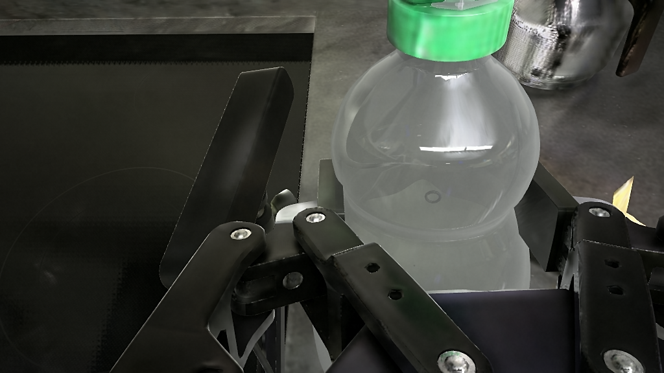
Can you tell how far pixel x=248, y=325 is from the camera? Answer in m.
Roughly 0.122 metres
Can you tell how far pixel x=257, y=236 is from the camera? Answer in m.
Roughly 0.117 metres
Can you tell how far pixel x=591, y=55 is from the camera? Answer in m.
Roughly 0.553 metres
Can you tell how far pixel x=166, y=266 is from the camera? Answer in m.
Roughly 0.267 metres
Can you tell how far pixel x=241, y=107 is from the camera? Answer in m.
Roughly 0.333 metres
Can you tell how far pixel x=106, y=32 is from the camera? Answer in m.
Roughly 0.724 metres
